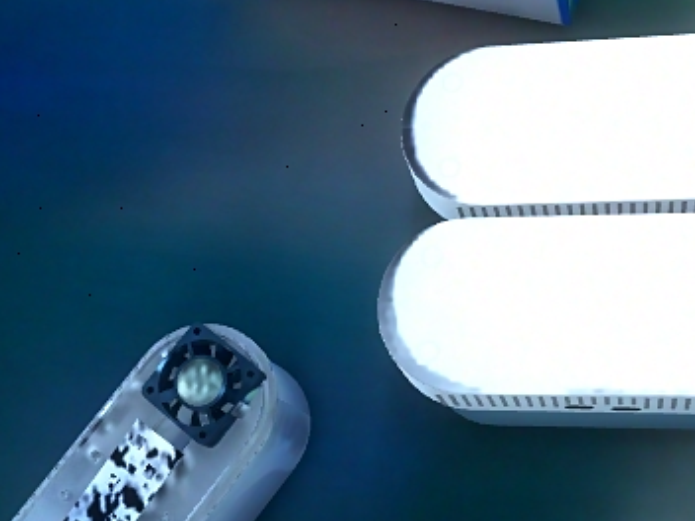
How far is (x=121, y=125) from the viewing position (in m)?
0.595

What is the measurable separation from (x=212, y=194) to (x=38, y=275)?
0.328 ft

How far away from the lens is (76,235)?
58.1 cm

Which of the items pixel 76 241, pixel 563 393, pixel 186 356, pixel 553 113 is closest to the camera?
pixel 563 393

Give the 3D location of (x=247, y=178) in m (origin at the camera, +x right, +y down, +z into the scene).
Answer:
(-0.051, -0.042, 0.567)

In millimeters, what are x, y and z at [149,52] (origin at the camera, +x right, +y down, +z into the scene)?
(-107, -113, 605)

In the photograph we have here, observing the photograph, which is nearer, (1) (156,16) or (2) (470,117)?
(2) (470,117)

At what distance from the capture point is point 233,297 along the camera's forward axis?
1.801ft

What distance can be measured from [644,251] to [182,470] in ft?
0.675

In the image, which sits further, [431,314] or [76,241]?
[76,241]

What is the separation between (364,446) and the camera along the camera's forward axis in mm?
511

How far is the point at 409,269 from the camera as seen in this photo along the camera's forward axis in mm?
439

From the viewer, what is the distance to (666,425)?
1.559ft

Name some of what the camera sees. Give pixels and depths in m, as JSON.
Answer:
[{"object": "translucent oblong housing", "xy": [243, 425], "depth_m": 0.463}]

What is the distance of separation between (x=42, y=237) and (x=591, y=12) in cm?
30.3

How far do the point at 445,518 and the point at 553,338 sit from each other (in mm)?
118

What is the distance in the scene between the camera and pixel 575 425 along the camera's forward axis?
1.599ft

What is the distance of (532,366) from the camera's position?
416mm
